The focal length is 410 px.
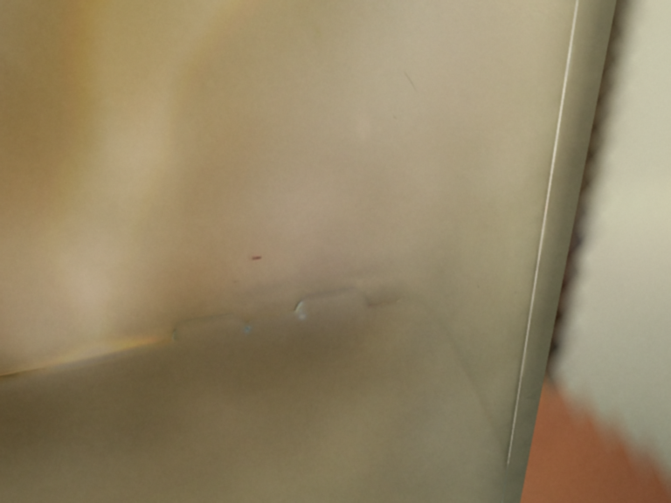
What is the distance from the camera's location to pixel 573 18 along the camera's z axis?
461 millimetres

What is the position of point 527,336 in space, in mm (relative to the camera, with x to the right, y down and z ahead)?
(298, 132, 639)

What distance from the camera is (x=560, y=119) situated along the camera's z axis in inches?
19.83

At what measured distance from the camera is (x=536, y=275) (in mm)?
595

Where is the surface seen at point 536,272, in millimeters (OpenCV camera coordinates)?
(290, 31, 594)

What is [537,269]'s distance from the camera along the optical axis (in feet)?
1.935

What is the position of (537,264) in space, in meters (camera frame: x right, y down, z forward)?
(0.289, 0.018, 0.588)

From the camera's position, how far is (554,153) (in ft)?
1.713

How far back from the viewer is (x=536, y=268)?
591 mm

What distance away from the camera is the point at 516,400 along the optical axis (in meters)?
0.696

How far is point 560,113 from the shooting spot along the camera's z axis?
502mm

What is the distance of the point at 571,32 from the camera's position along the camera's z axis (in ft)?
1.530
